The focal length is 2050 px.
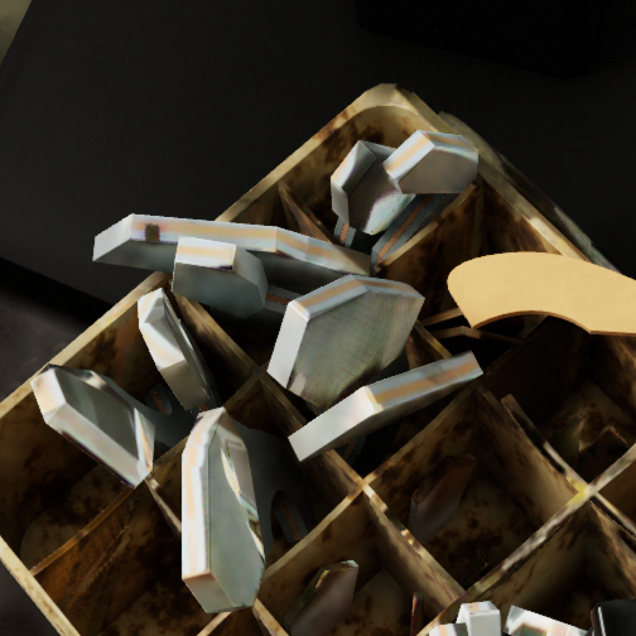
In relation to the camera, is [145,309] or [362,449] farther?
[362,449]

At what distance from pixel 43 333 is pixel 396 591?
0.242 m

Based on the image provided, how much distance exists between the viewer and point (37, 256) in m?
1.211

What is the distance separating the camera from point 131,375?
3.288ft

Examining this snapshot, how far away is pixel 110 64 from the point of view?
1.264 meters

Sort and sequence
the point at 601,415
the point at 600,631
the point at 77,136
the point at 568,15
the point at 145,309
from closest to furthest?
the point at 600,631 < the point at 145,309 < the point at 601,415 < the point at 568,15 < the point at 77,136

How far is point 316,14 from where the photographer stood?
1.263m

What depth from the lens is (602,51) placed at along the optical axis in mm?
1229

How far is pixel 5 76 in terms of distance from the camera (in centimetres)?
127.7

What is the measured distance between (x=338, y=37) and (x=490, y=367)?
0.388m

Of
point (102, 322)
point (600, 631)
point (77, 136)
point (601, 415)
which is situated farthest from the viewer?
point (77, 136)

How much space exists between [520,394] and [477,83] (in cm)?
31.1

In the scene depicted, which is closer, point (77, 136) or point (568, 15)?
point (568, 15)

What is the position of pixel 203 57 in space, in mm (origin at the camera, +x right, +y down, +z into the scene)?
(-70, -159, 1259)

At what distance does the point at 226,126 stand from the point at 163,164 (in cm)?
4.5

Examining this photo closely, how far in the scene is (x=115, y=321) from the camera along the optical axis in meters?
0.954

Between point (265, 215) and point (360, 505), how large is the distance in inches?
6.25

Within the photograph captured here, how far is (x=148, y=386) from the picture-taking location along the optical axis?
1023 millimetres

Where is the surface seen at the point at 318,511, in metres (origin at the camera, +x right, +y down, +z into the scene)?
(0.000, 0.096, 1.016)

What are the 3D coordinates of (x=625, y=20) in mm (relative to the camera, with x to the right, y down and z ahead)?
(185, -179, 1236)

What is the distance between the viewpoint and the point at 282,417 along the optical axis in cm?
95.3

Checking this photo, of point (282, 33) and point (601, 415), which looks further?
point (282, 33)

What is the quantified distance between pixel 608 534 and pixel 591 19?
390mm
